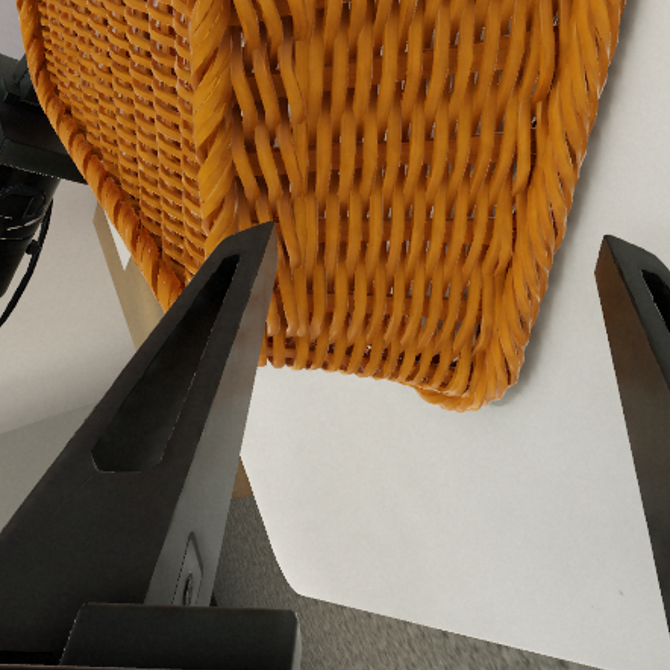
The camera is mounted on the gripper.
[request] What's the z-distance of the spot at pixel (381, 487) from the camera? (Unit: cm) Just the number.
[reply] 36.4
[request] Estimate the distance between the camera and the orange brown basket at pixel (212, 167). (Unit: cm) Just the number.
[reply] 16.7
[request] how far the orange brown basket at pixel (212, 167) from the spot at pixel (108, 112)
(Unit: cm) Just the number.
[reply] 13.9
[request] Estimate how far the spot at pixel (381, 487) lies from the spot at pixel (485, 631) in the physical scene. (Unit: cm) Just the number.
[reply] 8.1
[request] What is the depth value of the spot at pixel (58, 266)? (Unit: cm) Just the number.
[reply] 193.8
